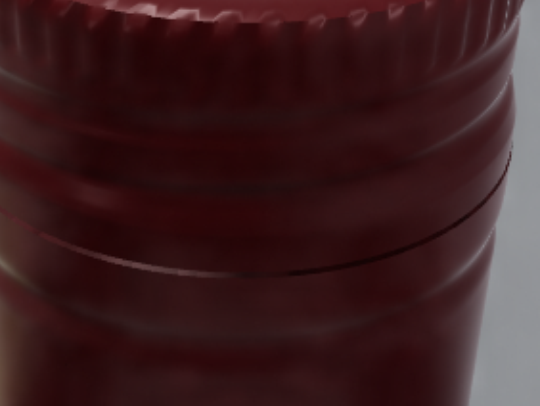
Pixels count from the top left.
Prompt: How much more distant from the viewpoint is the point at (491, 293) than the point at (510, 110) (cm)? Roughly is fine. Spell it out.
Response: twenty-one centimetres

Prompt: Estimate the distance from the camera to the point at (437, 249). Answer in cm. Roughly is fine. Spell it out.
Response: seven centimetres

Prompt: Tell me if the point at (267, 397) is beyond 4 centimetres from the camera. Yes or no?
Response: yes

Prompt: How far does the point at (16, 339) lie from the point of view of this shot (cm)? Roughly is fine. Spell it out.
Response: seven centimetres

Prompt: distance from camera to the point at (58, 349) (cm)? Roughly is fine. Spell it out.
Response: seven centimetres

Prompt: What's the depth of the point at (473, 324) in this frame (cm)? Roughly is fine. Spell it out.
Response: seven centimetres

